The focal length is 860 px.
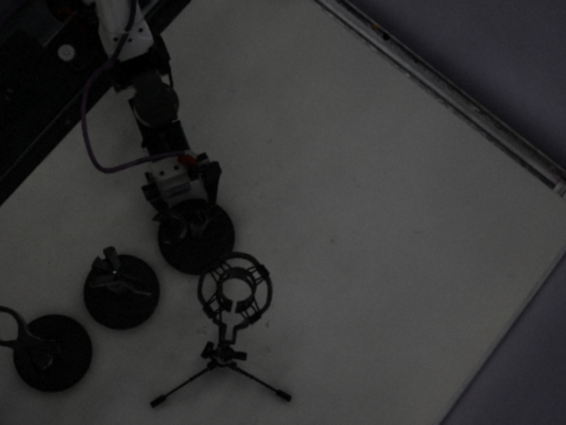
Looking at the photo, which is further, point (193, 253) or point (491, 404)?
point (193, 253)

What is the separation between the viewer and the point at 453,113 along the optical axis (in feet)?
4.545

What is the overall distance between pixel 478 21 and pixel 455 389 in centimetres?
54.2

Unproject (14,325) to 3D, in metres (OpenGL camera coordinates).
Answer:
(-0.390, -0.164, -1.244)

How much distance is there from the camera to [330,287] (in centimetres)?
130.5

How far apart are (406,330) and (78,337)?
1.593 ft

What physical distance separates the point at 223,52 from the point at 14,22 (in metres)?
0.328

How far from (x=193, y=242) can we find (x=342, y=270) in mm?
230

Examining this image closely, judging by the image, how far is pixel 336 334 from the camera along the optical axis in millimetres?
1291

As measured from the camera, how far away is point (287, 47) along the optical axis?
1.379m

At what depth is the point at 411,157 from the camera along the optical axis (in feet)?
4.467

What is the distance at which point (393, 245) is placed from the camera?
1.329 meters

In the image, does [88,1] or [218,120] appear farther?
[218,120]

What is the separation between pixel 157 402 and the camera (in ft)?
4.030

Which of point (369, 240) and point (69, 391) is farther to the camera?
point (369, 240)

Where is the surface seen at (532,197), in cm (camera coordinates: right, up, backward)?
(39.5, 2.4, -136.9)

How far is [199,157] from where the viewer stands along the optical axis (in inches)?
45.84
